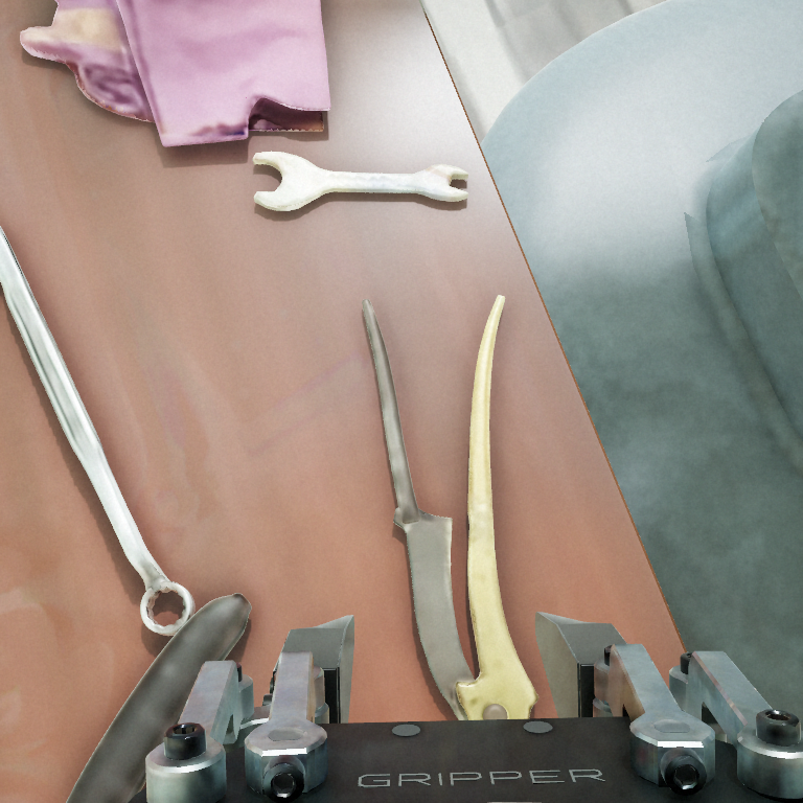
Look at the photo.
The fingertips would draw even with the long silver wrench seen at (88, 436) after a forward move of 7.4 cm.
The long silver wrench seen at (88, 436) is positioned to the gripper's left.
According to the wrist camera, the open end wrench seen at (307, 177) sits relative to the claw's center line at 13.8 cm up.
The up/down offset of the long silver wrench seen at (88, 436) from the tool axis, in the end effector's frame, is 4.2 cm up.
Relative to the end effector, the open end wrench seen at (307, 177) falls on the left.
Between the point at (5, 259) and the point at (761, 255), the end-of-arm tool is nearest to the point at (5, 259).
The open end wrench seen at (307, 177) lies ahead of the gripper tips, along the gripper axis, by 11.6 cm.
